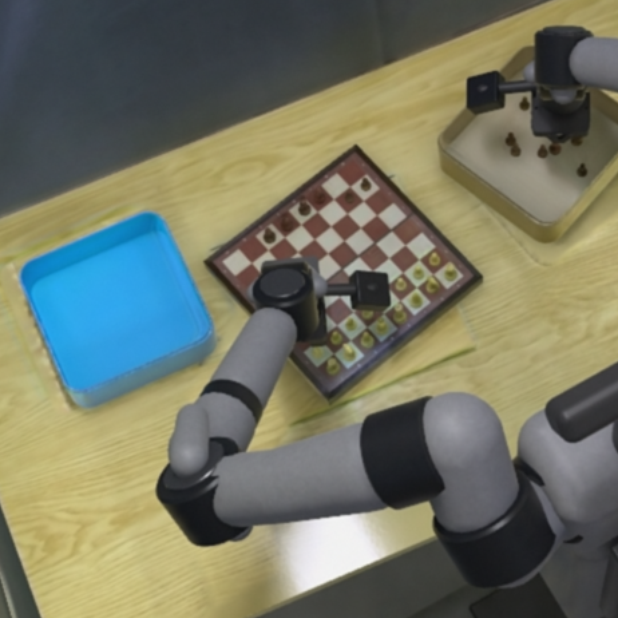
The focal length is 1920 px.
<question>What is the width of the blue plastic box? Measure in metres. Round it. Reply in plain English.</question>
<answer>Best guess: 0.2 m.</answer>
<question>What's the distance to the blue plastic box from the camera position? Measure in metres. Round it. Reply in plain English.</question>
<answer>Looks like 2.3 m.</answer>
